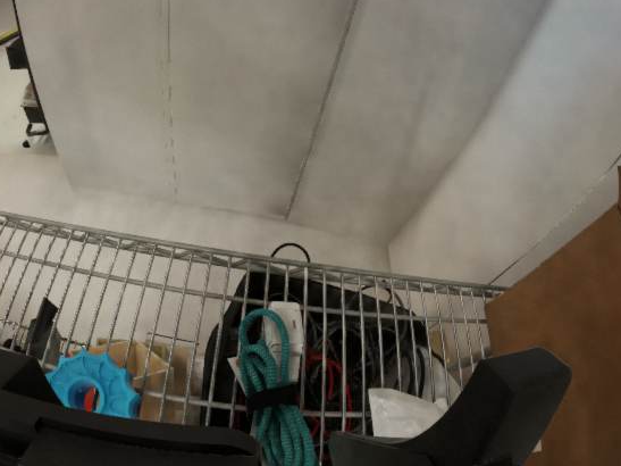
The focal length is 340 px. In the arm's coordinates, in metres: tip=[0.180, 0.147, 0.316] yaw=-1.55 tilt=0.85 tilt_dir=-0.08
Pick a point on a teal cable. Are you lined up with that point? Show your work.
Teal cable: at (279, 357)
Spot straight below the gripper: (224, 438)
Error right in the image ≈ 0.030 m
Error up in the image ≈ 0.064 m
Image right, in the arm's axes = (cos(yaw), sin(yaw)) = (cos(-1.55), sin(-1.55)) = (0.021, -1.000)
Image up, in the arm's axes = (-sin(yaw), cos(yaw)) = (1.000, 0.021)
Move = error right · image right + error up · image up = 0.030 · (0.021, -1.000) + 0.064 · (1.000, 0.021) = (0.065, -0.029) m
Goal = tip + move = (0.180, 0.147) + (0.065, -0.029) = (0.245, 0.118) m
Distance to move = √(0.065² + (-0.029)²) = 0.071 m
Lined up (within 0.02 m)? 0.071 ≥ 0.02, so no
